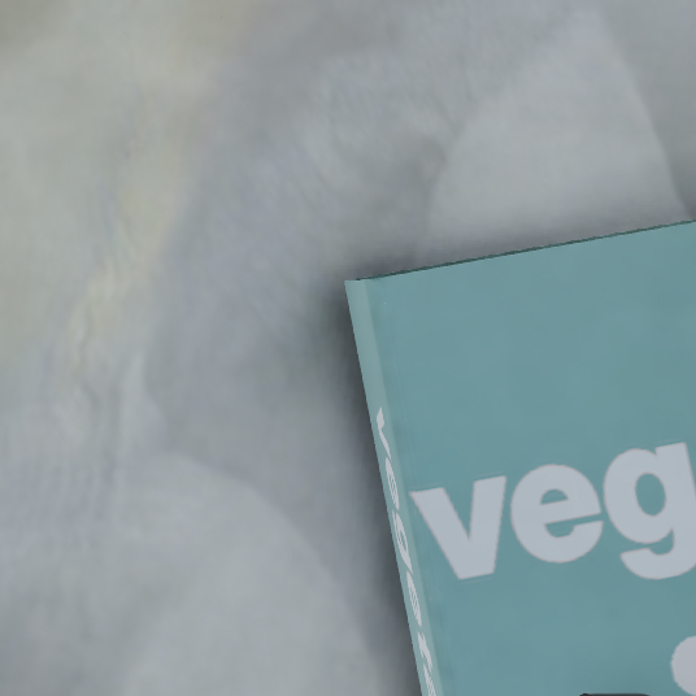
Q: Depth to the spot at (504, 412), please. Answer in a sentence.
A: The scene depth at the spot at (504, 412) is 11.4 centimeters.
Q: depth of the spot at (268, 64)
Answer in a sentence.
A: The camera is separated from the spot at (268, 64) by 10.5 centimeters.
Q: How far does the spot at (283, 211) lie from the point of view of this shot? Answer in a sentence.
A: The spot at (283, 211) has a depth from the camera of 11.6 centimeters.
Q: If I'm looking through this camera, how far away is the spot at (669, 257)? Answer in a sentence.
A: The camera is separated from the spot at (669, 257) by 11.8 centimeters.
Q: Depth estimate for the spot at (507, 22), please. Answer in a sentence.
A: From the viewpoint of this photo, the spot at (507, 22) is 13.5 centimeters away.
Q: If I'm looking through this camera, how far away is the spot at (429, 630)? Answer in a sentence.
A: The distance from the camera to the spot at (429, 630) comes out to 11.9 centimeters.
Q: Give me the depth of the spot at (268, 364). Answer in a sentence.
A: From the viewpoint of this photo, the spot at (268, 364) is 12.9 centimeters away.
